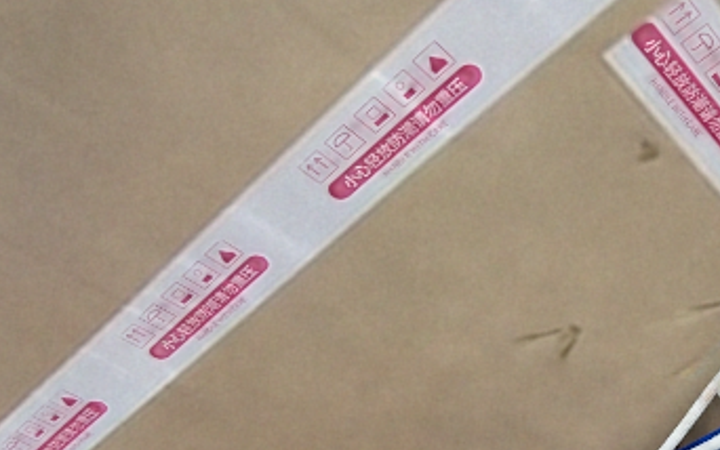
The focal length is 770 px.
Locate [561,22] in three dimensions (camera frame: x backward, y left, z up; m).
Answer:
(-0.290, -0.077, 0.078)

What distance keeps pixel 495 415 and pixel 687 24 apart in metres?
0.240

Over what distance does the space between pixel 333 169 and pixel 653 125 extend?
138mm

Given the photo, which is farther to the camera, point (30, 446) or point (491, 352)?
point (30, 446)

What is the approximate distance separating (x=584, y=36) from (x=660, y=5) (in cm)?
3.1

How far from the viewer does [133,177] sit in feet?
1.114

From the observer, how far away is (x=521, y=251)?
14.17 inches

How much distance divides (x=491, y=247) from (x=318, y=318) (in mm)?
95

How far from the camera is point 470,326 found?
39.0 centimetres

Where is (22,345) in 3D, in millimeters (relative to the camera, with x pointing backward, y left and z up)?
(-401, 162, -60)

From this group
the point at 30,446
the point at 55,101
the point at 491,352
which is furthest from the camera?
the point at 30,446

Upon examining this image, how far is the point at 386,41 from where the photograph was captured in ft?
0.977

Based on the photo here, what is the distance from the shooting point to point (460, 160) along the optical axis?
33.1 centimetres

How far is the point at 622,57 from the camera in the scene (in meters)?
0.298

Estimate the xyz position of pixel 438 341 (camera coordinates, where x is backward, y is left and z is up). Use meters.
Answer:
(-0.397, -0.042, -0.061)

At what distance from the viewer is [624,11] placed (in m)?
0.286

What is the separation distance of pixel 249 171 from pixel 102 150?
0.058m

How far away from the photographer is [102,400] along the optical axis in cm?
42.5

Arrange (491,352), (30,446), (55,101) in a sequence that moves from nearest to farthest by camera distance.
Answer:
(55,101), (491,352), (30,446)

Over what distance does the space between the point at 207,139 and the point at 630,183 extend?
183 millimetres

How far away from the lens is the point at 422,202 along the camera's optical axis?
34.5cm
